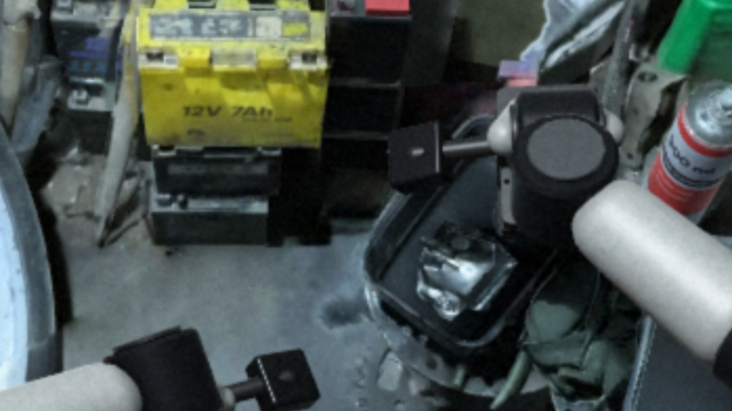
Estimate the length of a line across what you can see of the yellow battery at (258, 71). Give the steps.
Real size ≈ 14.9 cm
Edges: (138, 70), (328, 73)
Apparent size = √((328 − 138)² + (73 − 70)²) = 190 px
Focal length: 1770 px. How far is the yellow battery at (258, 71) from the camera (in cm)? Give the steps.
Depth = focal length × real size / apparent size = 1770 × 14.9 / 190 = 138.8 cm
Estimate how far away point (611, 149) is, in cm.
105.0
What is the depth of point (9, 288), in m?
1.517
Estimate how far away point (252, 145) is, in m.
1.471
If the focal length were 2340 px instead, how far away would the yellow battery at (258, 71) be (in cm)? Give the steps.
Depth = focal length × real size / apparent size = 2340 × 14.9 / 190 = 183.5 cm
